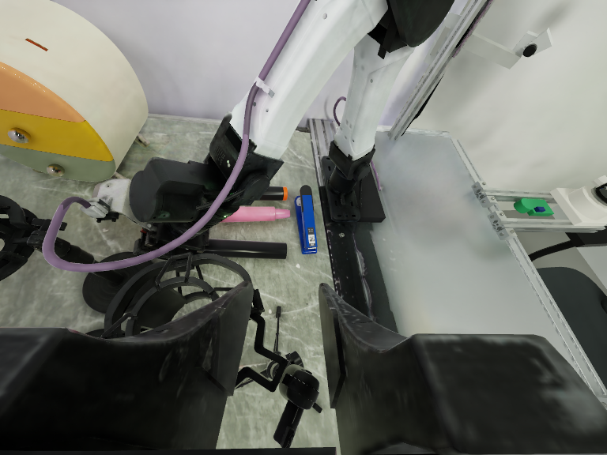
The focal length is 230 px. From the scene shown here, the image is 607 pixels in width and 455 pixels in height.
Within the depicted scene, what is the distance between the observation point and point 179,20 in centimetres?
49.2

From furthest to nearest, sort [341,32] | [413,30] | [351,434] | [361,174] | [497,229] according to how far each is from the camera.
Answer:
[497,229], [361,174], [413,30], [341,32], [351,434]

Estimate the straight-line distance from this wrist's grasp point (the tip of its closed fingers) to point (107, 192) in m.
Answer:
0.30

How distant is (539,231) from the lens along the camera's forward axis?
678mm

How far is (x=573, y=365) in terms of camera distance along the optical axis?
1.653ft

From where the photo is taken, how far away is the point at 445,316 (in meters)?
0.49

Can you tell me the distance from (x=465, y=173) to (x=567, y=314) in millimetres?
713

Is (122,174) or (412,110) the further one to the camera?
(412,110)

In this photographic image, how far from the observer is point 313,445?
13.82 inches

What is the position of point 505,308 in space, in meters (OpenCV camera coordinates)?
(0.476, 0.191, 0.538)

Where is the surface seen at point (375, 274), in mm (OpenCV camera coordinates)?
(159, 105, 507)

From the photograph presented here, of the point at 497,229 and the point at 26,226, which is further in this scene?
the point at 497,229

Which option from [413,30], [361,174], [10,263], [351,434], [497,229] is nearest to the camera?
[351,434]

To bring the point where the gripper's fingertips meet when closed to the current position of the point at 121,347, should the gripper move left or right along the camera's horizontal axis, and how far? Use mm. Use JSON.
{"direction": "left", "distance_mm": 24}

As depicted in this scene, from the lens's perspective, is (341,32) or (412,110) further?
(412,110)

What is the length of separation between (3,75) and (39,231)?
0.22m

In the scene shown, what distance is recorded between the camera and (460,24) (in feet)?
1.67

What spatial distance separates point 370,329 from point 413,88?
832mm

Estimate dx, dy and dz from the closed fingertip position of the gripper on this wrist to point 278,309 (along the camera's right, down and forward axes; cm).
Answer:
(-3.5, 11.8, 28.2)

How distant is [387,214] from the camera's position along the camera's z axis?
600 millimetres

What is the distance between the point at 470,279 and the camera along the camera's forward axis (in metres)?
0.56

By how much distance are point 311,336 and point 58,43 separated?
0.61m

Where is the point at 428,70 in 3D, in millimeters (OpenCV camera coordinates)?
(327, -410, 595)

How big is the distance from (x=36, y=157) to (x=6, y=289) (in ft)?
0.76

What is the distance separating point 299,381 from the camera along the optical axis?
0.423ft

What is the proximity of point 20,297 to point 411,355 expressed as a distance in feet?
1.95

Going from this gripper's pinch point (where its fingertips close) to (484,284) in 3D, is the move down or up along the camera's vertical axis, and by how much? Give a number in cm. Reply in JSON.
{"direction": "down", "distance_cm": 10.7}
